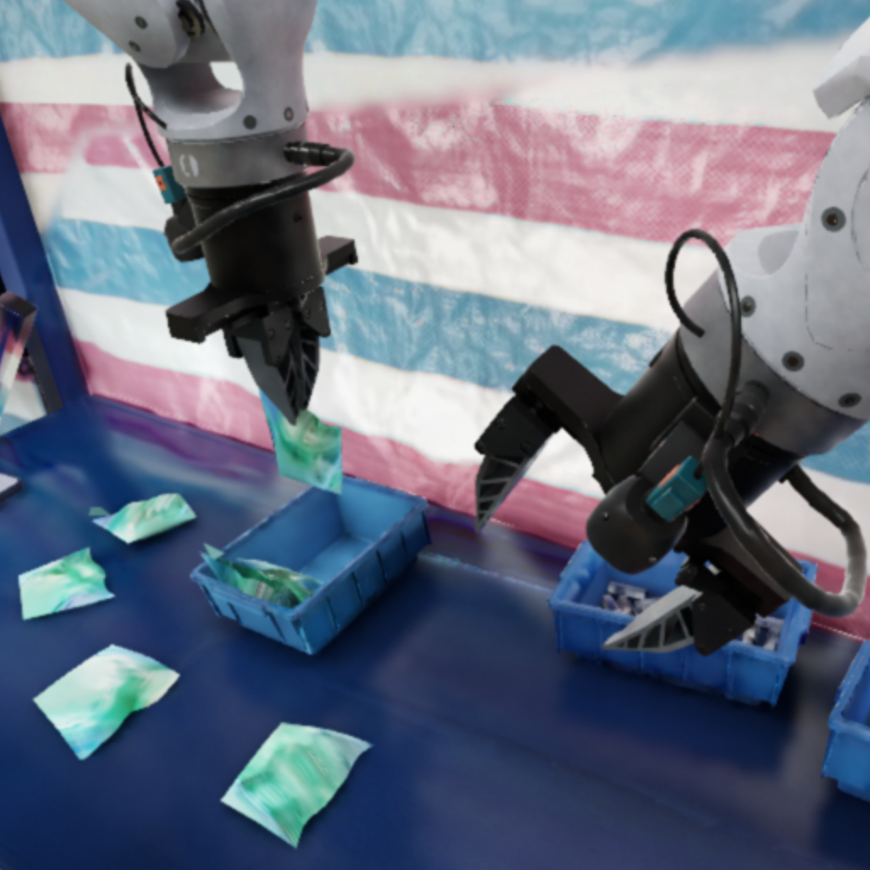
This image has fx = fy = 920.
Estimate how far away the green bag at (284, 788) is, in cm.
53.1
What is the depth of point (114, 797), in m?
0.524
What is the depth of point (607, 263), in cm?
63.3
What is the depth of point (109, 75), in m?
0.804
